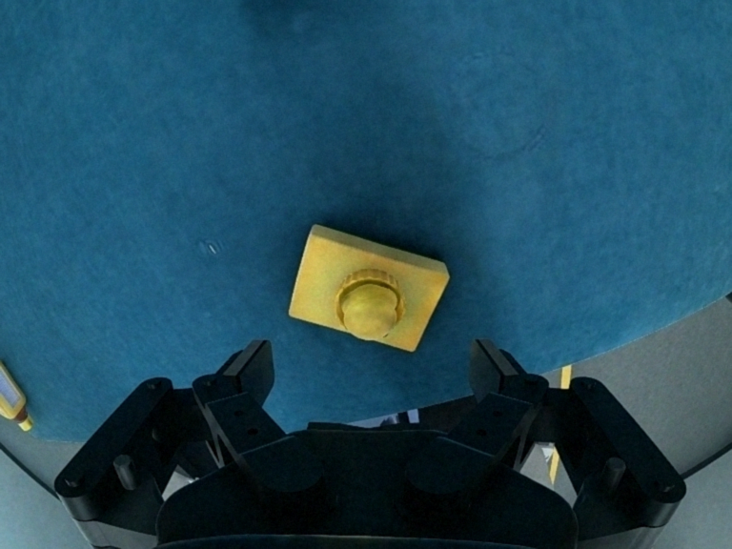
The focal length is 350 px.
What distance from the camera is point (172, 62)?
18.2 cm

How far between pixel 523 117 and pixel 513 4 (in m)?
0.078

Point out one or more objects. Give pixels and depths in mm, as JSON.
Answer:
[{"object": "yellow rubber duck", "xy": [376, 311], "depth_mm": 206}, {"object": "yellow sponge", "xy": [420, 294], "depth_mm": 238}]

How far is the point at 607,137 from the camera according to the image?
0.657 feet

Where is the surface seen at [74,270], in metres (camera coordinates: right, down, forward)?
(-0.287, -0.004, 0.264)

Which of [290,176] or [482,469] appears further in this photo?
[290,176]

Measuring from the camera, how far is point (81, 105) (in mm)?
189

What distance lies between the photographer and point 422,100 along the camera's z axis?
198mm

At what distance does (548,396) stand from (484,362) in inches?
1.21

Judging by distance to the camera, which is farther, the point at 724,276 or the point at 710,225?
the point at 724,276

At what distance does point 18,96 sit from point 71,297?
0.700ft

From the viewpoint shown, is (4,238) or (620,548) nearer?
(620,548)

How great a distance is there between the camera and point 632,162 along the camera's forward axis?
0.207 meters

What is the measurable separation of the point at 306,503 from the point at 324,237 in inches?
7.10

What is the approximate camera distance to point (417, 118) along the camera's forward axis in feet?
0.670

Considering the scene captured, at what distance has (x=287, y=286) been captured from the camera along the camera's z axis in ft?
0.876

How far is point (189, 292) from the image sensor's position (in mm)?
272

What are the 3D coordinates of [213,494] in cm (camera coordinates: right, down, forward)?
(-3.0, 4.4, 5.6)
